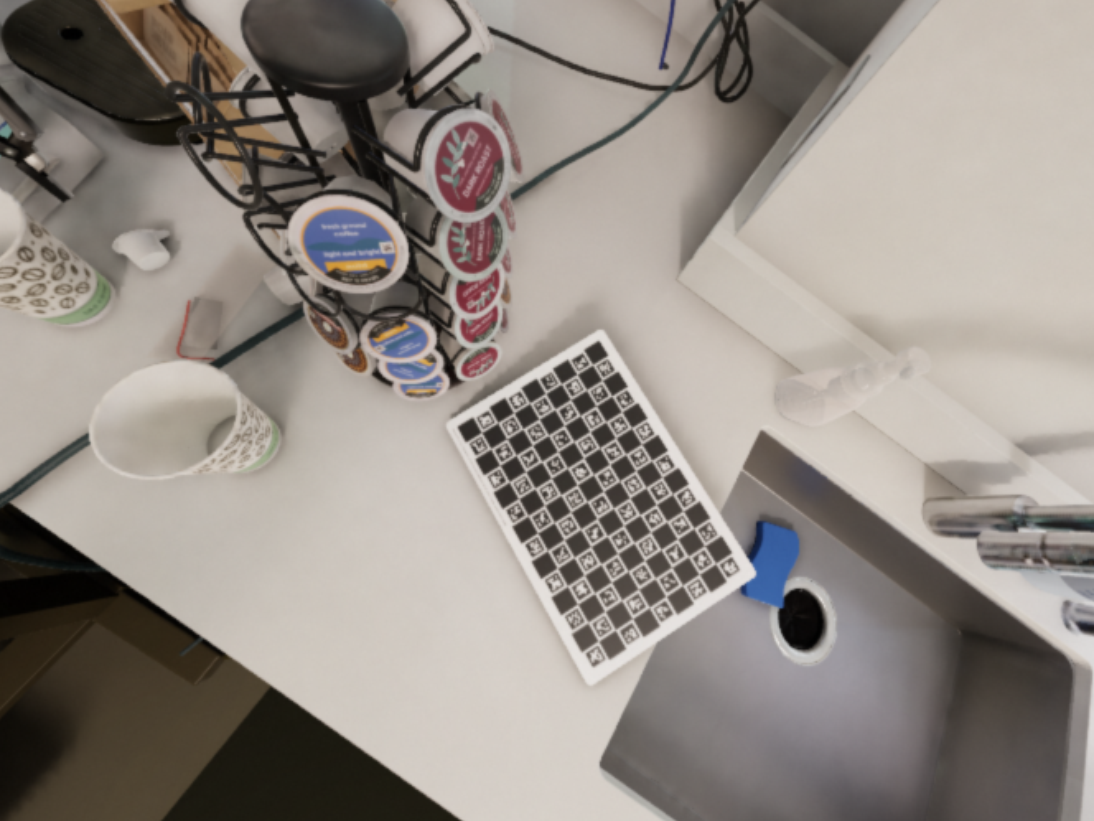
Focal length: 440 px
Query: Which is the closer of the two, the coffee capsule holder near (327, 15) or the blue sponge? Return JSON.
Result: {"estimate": "coffee capsule holder"}
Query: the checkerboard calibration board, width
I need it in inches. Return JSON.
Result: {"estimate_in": 7.8}
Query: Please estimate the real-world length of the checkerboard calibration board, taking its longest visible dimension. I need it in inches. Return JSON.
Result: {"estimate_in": 11.8}
